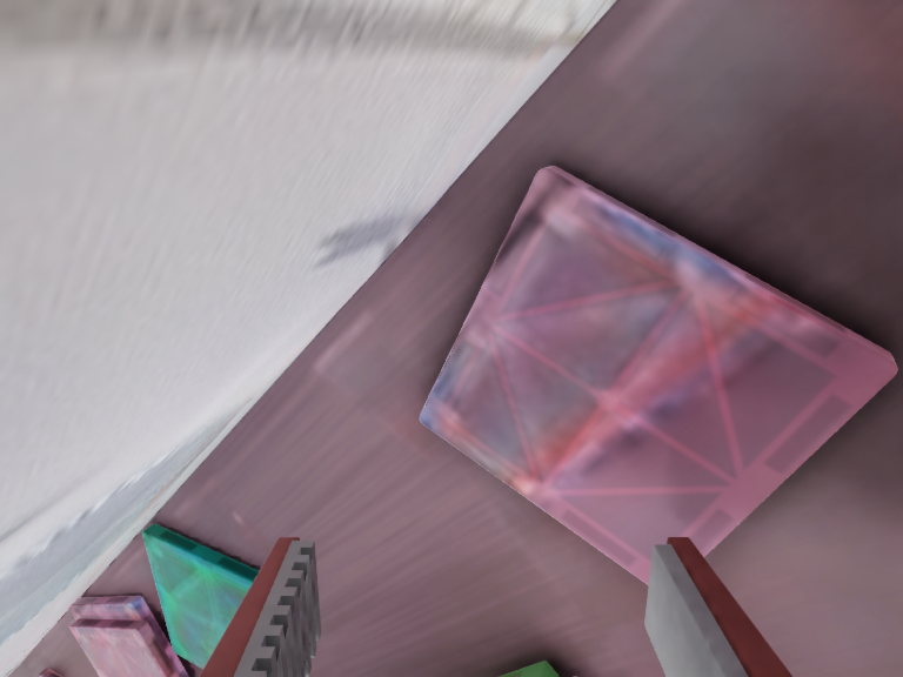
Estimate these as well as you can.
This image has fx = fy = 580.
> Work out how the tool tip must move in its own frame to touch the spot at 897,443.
right: 0.079 m / up: 0.023 m / forward: 0.011 m
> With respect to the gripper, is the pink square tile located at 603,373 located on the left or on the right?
right
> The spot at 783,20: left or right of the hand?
right
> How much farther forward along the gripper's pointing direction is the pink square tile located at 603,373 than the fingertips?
~0.029 m
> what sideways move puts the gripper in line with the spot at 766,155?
right: 0.051 m
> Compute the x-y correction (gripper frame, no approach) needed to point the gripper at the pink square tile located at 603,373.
right: 0.027 m / up: 0.031 m
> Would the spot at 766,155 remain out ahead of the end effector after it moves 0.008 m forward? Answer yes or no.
yes
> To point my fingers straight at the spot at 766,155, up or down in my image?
up
